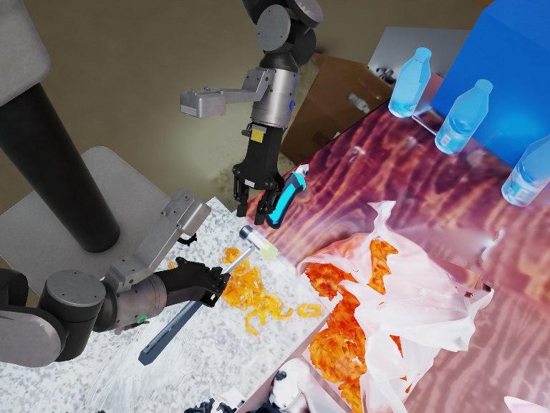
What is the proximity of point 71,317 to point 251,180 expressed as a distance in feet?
1.045

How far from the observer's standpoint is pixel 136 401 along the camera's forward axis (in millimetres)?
624

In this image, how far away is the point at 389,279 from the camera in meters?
0.665

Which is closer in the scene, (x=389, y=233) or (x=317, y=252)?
(x=389, y=233)

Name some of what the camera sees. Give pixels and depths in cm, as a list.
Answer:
- speckled slab [224,368]: 66.0 cm

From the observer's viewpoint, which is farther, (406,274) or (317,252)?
(317,252)

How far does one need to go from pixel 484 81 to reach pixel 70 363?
84.8 centimetres

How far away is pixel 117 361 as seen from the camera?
0.639 m

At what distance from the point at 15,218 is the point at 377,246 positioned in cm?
112.3

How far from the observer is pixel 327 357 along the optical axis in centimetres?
67.0

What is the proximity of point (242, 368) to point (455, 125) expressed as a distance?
2.011ft

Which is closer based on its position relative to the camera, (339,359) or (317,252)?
(339,359)

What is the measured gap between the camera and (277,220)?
815 mm

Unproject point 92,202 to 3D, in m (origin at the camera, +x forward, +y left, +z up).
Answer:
(1.043, 0.467, 0.010)

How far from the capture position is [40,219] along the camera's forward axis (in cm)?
126.7

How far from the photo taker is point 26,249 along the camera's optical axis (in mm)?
1216

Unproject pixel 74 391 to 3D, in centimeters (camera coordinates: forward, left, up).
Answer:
(62.1, 30.7, -28.3)

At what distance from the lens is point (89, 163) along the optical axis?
1382 millimetres
